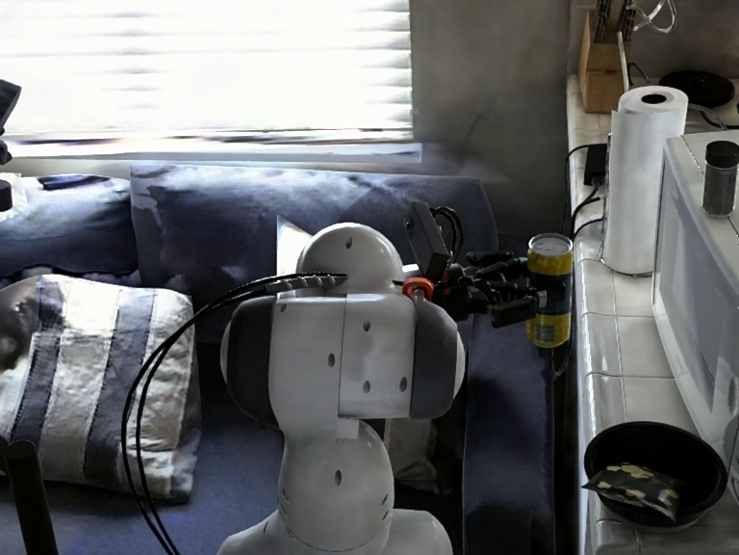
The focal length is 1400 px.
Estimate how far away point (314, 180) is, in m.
2.795
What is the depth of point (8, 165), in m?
3.154
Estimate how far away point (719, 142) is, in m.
1.805
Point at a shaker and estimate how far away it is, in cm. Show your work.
Pixel: (716, 205)
Opposite edges: (702, 188), (735, 191)
Size in the image = √((735 - 702)² + (191 - 188)²) = 33 px
Physical size ≈ 4.2 cm
Depth = focal length · physical size / size in the image = 1400 · 4.2 / 33 = 178.2 cm
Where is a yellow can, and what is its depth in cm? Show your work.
Pixel: (547, 269)
Opposite edges: (548, 347), (551, 233)
Size in the image = √((551 - 548)² + (347 - 233)²) = 114 px
Physical size ≈ 15.0 cm
Depth = focal length · physical size / size in the image = 1400 · 15.0 / 114 = 184.2 cm
